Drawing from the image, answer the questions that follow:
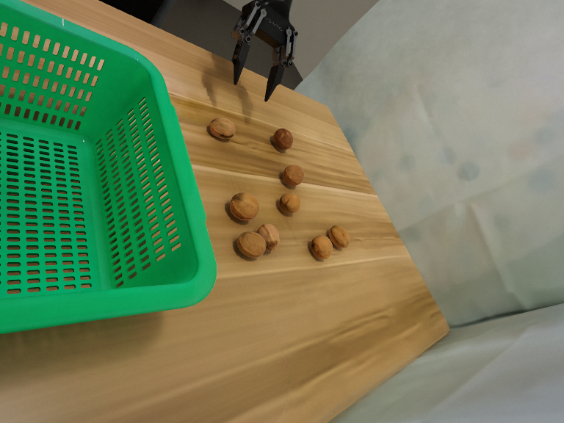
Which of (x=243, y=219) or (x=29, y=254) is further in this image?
(x=243, y=219)

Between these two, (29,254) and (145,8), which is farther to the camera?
(145,8)

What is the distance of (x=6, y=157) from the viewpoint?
0.947 ft

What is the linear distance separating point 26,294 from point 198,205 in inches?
5.44

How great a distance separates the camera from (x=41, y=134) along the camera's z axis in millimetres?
322

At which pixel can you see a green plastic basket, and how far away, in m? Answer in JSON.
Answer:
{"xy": [129, 71], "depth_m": 0.321}

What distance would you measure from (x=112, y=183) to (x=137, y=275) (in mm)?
100

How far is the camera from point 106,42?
300mm

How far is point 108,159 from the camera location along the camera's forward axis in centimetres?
32.7

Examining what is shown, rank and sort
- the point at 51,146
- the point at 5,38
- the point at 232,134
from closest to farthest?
1. the point at 5,38
2. the point at 51,146
3. the point at 232,134

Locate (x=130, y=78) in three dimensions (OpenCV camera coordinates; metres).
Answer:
(-0.146, -0.128, 0.324)

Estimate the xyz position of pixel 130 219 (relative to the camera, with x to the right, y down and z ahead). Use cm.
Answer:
(-13.0, 0.7, 28.8)

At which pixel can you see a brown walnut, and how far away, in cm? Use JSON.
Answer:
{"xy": [335, 236], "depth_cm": 54.6}

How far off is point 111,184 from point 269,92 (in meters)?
0.31

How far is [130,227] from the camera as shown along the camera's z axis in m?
0.29

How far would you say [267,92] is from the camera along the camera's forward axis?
545 millimetres

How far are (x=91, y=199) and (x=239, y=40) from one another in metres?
0.33

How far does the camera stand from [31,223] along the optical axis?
0.28 metres

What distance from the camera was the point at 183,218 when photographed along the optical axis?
0.25 meters
